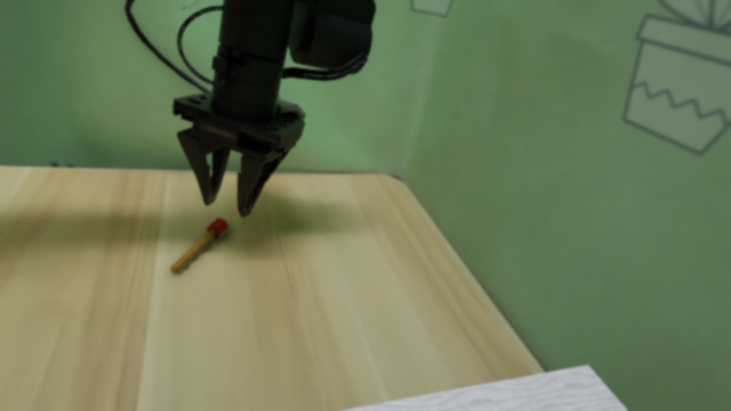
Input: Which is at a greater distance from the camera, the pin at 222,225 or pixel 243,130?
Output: The pin at 222,225, I'd say.
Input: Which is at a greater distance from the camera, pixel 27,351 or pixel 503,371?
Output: Pixel 503,371, I'd say.
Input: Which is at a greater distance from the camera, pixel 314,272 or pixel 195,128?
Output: Pixel 314,272, I'd say.
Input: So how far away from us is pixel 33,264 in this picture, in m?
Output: That's 0.372 meters.
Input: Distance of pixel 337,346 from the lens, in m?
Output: Maybe 0.365 meters.
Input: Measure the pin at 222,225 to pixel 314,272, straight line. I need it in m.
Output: The distance is about 0.110 meters.
